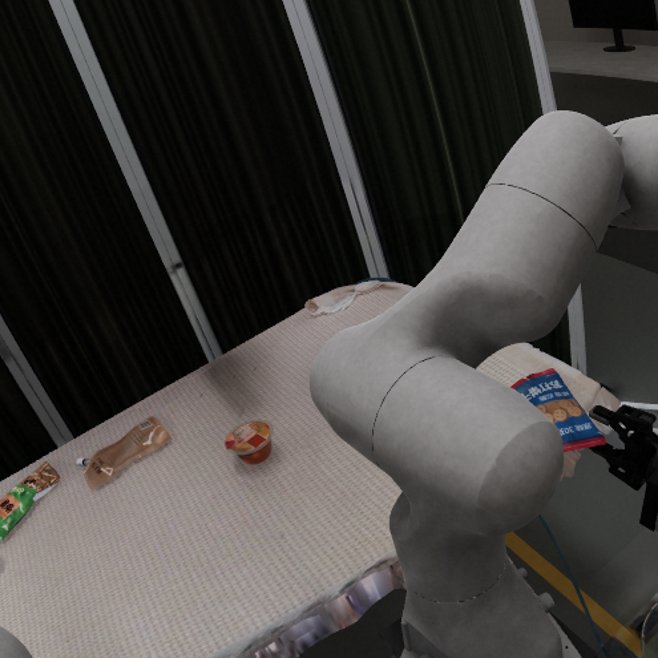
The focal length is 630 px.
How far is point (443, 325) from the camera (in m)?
0.487
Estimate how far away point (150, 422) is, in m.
1.255
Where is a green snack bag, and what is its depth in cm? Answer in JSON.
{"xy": [43, 475], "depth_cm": 121.8}
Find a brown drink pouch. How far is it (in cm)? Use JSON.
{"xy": [149, 428], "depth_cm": 121.6}
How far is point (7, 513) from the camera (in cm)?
113.5
